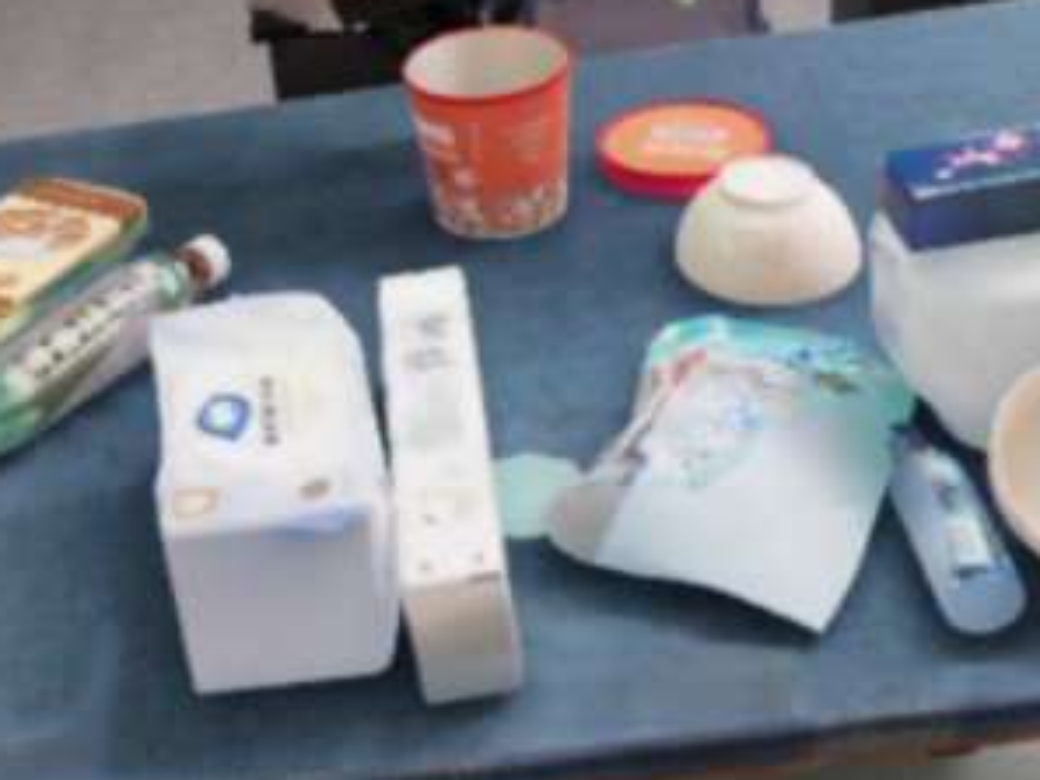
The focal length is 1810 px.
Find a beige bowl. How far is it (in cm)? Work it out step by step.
Pixel: (796, 225)
Endpoints: (679, 230), (853, 230)
Size in the image = 853 - 679 = 174 px
Physical size ≈ 10.4 cm
Depth = focal length * physical size / size in the image = 1810 * 10.4 / 174 = 108.2 cm
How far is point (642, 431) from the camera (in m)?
0.937
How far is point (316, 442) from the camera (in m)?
0.888
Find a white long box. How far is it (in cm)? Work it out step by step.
Pixel: (463, 547)
Endpoints: (392, 492), (492, 477)
Size in the image = sqrt((492 - 392)^2 + (492 - 477)^2) = 101 px
Physical size ≈ 4.9 cm
Depth = focal length * physical size / size in the image = 1810 * 4.9 / 101 = 87.8 cm
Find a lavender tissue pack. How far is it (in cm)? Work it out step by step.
Pixel: (313, 519)
Endpoints: (158, 500), (384, 475)
Size in the image = sqrt((384 - 158)^2 + (500 - 475)^2) = 227 px
Physical size ≈ 10.9 cm
Depth = focal length * physical size / size in the image = 1810 * 10.9 / 227 = 86.9 cm
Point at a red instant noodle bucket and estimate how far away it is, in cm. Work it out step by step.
Pixel: (488, 152)
Endpoints: (486, 28), (486, 237)
Size in the image = 237 - 28 = 209 px
Physical size ≈ 14.6 cm
Depth = focal length * physical size / size in the image = 1810 * 14.6 / 209 = 126.4 cm
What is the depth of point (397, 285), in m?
1.041
